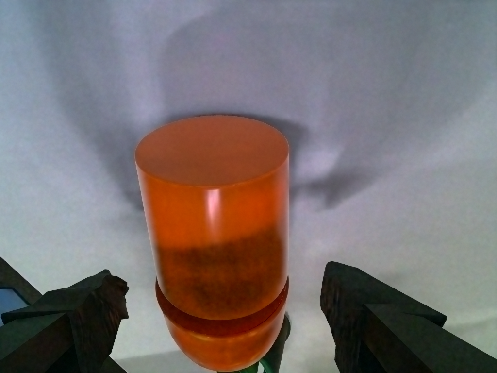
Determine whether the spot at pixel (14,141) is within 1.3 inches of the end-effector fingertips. No
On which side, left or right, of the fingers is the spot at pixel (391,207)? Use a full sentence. With the gripper as reference, the spot at pixel (391,207) sits to the right.
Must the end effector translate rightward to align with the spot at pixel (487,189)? Yes
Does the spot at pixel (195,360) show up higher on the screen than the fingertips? No.
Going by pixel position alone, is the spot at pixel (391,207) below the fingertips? No.
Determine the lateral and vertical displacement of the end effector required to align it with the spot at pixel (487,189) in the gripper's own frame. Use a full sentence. The gripper should go 3.4 inches to the right and 1.1 inches up.
